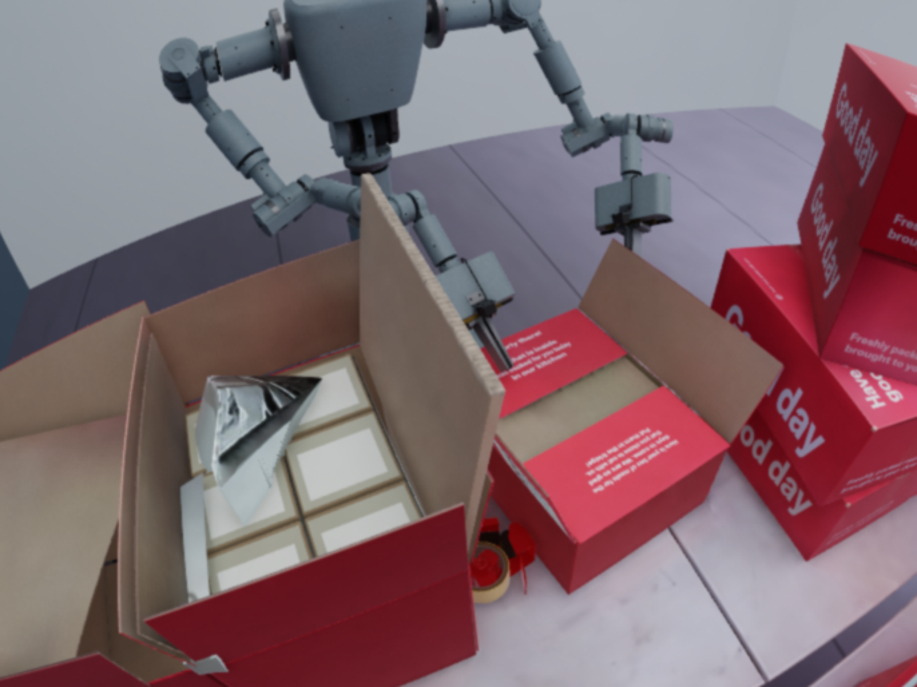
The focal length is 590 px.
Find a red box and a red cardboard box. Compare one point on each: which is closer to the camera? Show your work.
Red box: pixel (870, 305), depth ≈ 65.5 cm
Red cardboard box: pixel (606, 463), depth ≈ 86.9 cm
Comparison: 65.5 < 86.9
Closer to the camera: red box
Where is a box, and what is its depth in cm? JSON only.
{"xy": [290, 544], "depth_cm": 62.7}
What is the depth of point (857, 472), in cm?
75.3
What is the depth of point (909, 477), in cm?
88.2
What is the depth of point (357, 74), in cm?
105.3
